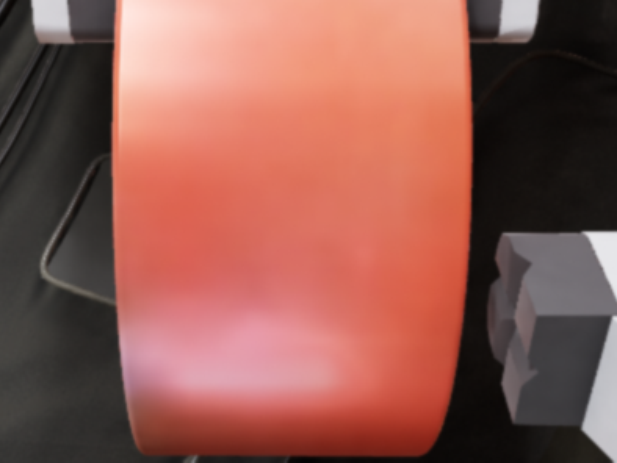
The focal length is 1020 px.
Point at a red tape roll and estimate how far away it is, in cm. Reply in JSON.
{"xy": [334, 323], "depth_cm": 11.7}
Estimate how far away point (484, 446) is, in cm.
25.7
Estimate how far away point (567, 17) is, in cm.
31.5
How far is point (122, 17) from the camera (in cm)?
11.5
